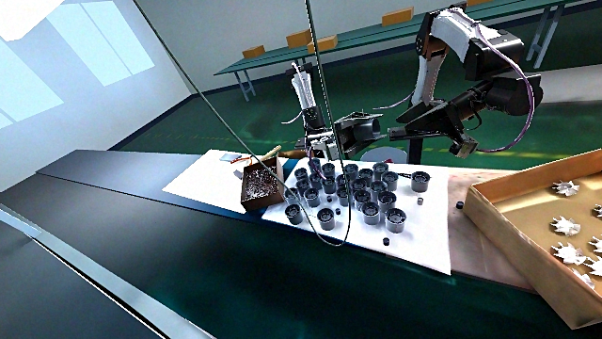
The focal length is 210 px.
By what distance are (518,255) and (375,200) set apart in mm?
347

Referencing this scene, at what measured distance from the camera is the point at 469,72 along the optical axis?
0.453m

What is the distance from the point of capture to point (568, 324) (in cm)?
38.3

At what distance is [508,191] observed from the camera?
0.571 metres

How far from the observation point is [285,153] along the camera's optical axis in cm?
169.6

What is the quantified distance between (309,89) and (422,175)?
18.70 inches

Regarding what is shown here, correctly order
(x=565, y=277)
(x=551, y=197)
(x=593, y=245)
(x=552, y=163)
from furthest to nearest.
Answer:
(x=551, y=197) > (x=552, y=163) > (x=593, y=245) > (x=565, y=277)

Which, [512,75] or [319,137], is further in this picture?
[319,137]

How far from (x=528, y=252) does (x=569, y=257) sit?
123 mm

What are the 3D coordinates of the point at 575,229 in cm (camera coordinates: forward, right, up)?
(47.8, 63.6, -13.8)

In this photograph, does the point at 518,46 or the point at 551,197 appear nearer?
the point at 518,46

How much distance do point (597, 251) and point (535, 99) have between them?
38.2 cm

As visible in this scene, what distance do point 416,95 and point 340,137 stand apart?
468mm

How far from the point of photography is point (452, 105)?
17.96 inches

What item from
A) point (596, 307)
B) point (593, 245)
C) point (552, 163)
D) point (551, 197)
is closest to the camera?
point (596, 307)

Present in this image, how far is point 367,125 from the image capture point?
517mm

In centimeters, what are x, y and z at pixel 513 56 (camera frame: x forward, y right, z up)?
(40.8, 42.0, 22.4)

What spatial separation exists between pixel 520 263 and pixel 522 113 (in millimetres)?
322

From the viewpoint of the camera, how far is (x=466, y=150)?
49.2cm

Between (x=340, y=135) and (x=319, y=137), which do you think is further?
(x=319, y=137)

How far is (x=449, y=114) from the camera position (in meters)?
0.435

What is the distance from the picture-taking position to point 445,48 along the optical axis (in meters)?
0.623

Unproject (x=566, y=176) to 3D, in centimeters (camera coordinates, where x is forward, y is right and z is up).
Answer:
(56.6, 72.9, -1.9)
